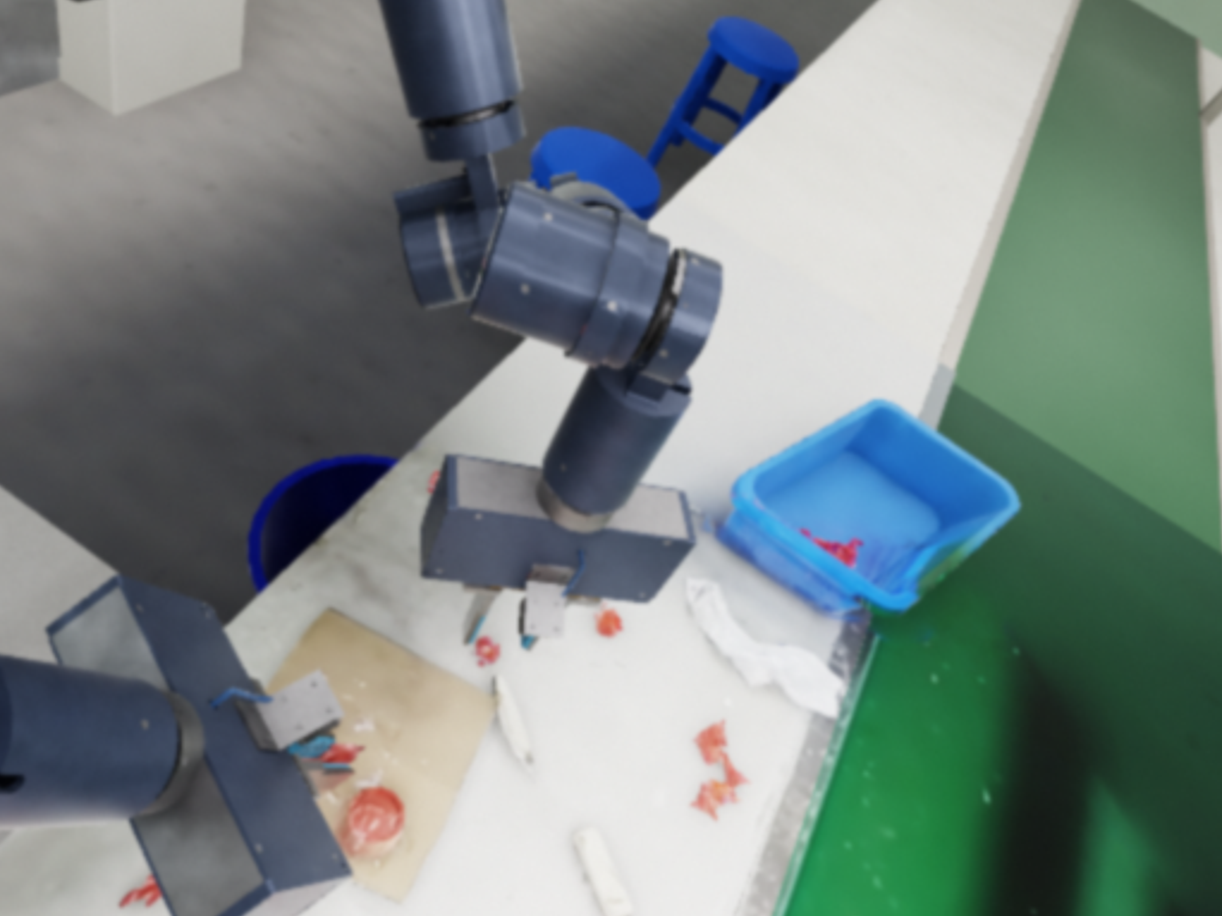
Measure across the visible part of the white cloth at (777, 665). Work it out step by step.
Actual size ≈ 15.6 cm
Edge pixels: (686, 599), (836, 709)
Size in the image = √((836 - 686)² + (709 - 599)²) = 186 px
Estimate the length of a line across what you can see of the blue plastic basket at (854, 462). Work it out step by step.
Actual size ≈ 18.1 cm
Edge pixels: (804, 438), (933, 585)
Size in the image = √((933 - 804)² + (585 - 438)²) = 196 px
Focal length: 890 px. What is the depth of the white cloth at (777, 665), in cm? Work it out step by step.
Distance from the camera = focal length · actual size / size in the image = 890 · 15.6 / 186 = 74.6 cm
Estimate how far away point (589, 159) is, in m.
1.91
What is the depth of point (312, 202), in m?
2.23
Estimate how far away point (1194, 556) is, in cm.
112.6
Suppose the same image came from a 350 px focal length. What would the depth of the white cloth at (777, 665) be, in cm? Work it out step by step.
Distance from the camera = focal length · actual size / size in the image = 350 · 15.6 / 186 = 29.4 cm
